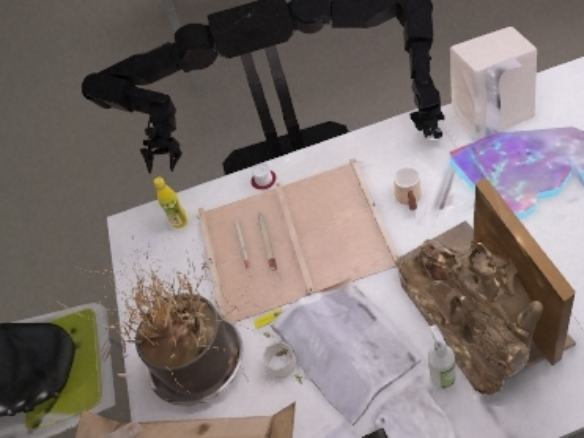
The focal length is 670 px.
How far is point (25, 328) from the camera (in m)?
2.31
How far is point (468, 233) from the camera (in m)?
2.05
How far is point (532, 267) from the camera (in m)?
1.59
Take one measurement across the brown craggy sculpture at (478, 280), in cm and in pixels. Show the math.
Real size ≈ 47.7 cm
Endpoints: (441, 233), (541, 361)
Size in the image = √((541 - 441)² + (361 - 233)²) = 162 px
